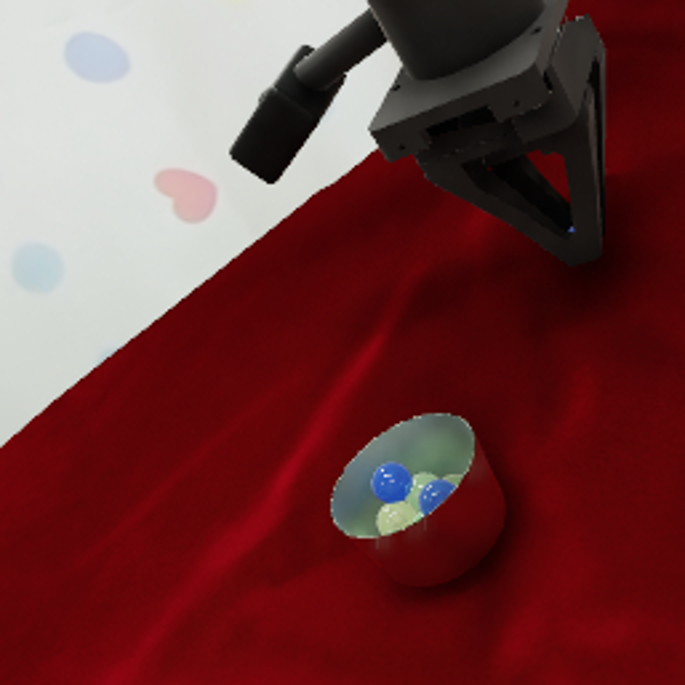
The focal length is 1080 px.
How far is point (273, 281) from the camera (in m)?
0.600
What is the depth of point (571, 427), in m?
0.369
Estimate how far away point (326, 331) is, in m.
0.519
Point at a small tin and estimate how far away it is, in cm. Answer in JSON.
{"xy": [451, 545], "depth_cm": 32.8}
